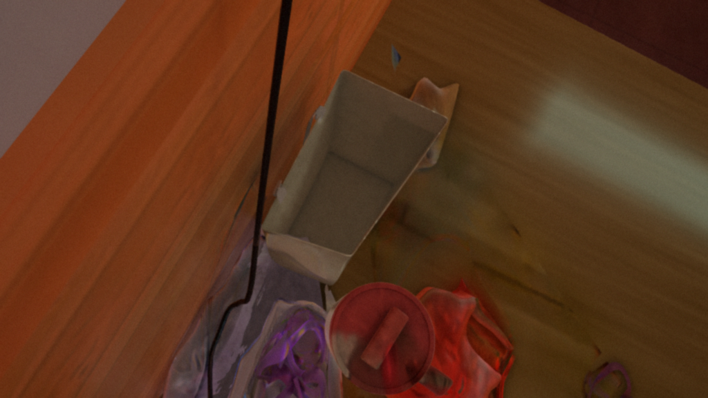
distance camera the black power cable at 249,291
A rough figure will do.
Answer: 43 cm.
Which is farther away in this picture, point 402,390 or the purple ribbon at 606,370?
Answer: The purple ribbon at 606,370.
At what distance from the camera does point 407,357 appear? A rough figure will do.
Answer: 42 cm.
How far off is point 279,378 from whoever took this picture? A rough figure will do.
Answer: 59 cm.
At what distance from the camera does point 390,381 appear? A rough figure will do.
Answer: 42 cm.
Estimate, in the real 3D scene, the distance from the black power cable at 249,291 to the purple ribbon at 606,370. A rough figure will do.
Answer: 55 cm.
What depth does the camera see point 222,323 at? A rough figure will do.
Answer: 48 cm.
